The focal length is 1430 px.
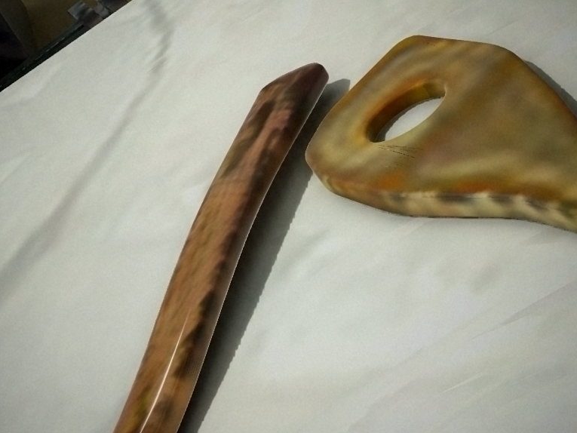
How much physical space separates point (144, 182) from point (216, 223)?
3.29 inches

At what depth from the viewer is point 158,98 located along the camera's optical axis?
1.645 feet

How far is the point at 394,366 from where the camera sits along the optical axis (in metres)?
0.31

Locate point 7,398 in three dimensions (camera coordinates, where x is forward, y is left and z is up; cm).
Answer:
(39.4, 7.7, -5.0)

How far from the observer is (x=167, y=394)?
1.090 feet

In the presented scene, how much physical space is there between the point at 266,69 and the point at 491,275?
0.17 meters

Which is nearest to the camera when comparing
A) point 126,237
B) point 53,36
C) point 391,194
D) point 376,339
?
point 376,339

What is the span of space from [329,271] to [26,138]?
0.23 metres

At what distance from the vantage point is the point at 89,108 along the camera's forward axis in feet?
1.74

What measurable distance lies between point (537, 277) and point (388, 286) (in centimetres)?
4.1

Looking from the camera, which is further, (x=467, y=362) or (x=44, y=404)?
(x=44, y=404)

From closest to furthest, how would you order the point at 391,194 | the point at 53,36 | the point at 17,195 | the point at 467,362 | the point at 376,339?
the point at 467,362 < the point at 376,339 < the point at 391,194 < the point at 17,195 < the point at 53,36

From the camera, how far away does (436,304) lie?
12.51 inches

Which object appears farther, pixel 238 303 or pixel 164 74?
pixel 164 74

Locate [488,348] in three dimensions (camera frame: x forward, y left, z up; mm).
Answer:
(296, -41, -27)

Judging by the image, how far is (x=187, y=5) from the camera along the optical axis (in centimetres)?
55.9

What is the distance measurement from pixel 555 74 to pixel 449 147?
38mm

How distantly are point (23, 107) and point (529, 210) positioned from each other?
30.4 centimetres

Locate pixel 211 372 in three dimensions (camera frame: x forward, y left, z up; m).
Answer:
(0.347, 0.019, -0.038)

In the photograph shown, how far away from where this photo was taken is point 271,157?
15.40 inches

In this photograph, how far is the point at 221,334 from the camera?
1.174 ft

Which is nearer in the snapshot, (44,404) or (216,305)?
(216,305)

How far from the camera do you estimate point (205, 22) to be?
1.751ft
